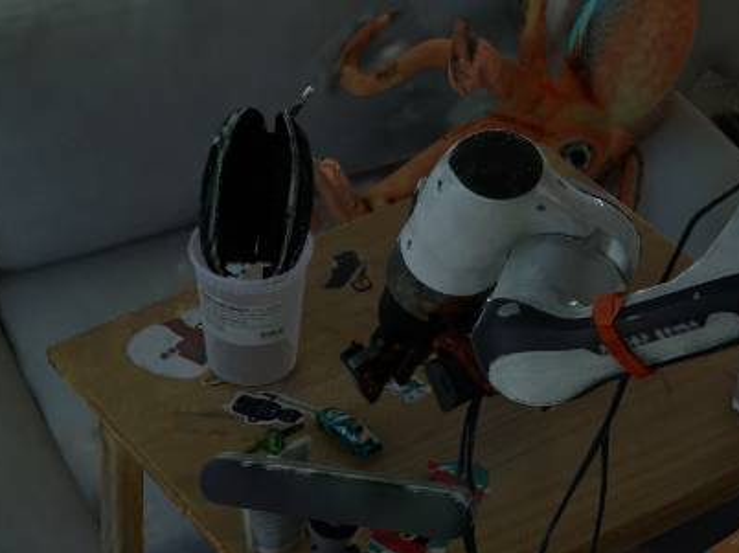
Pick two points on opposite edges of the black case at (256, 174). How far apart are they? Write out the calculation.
Actual size ~ 14.4 cm
Endpoints: (256, 108), (256, 264)
Apparent size = 264 - 108 = 156 px
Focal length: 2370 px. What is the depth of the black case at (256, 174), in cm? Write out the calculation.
Distance = focal length * actual size / apparent size = 2370 * 14.4 / 156 = 218.8 cm
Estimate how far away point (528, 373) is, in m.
1.801
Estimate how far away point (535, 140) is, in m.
3.139
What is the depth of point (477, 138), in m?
1.830
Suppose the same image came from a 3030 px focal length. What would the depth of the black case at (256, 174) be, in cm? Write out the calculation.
Distance = focal length * actual size / apparent size = 3030 * 14.4 / 156 = 279.7 cm
